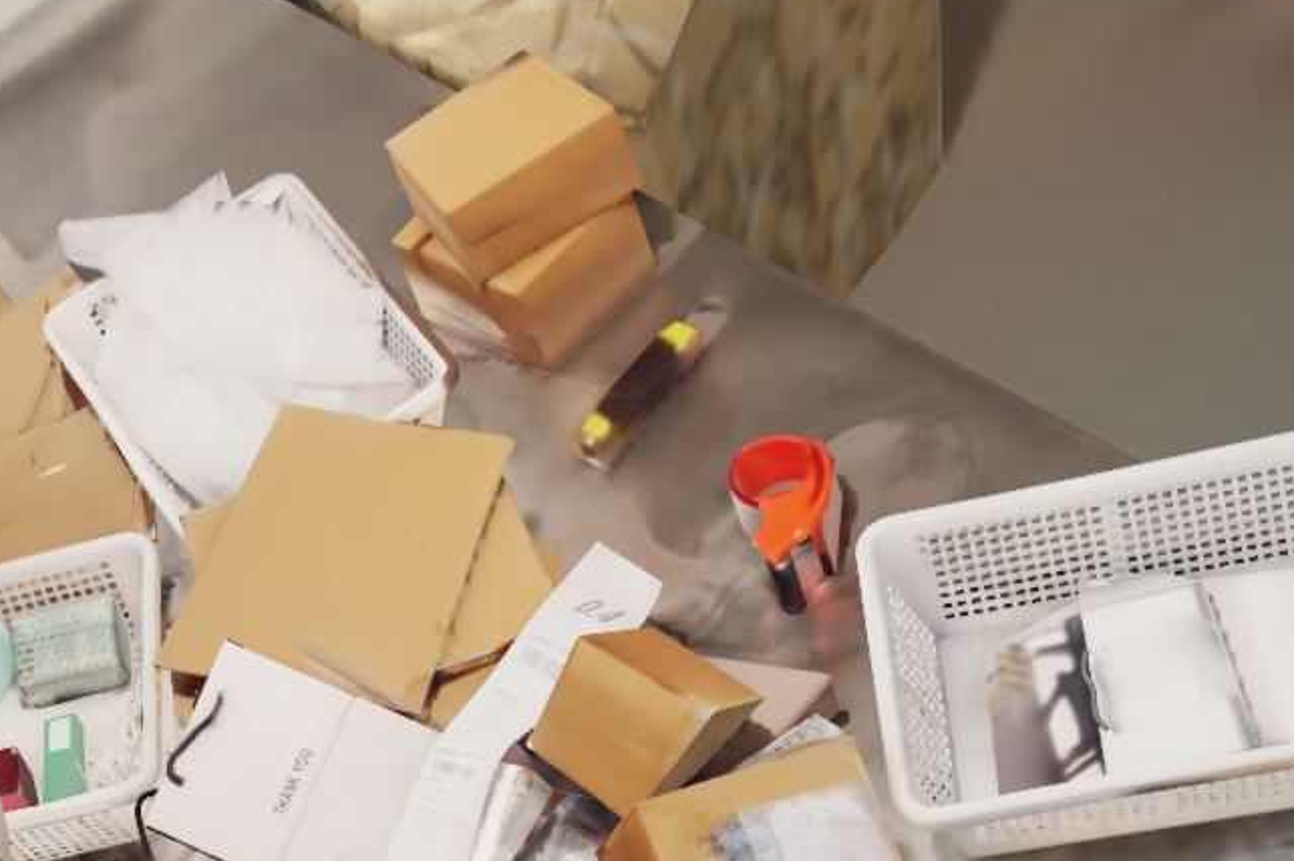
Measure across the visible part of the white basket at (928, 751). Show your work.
Actual span: about 29.1 cm
Edge pixels: (1110, 470), (1185, 824)
Span in the image = sqrt((1185 - 1110)^2 + (824 - 470)^2) = 362 px
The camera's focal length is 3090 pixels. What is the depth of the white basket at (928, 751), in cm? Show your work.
Depth = focal length * actual span / span in the image = 3090 * 29.1 / 362 = 248.4 cm
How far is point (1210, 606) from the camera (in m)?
2.516
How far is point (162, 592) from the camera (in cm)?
296.6
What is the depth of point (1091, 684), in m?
2.494
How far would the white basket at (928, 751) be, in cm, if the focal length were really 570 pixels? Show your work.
Depth = focal length * actual span / span in the image = 570 * 29.1 / 362 = 45.8 cm
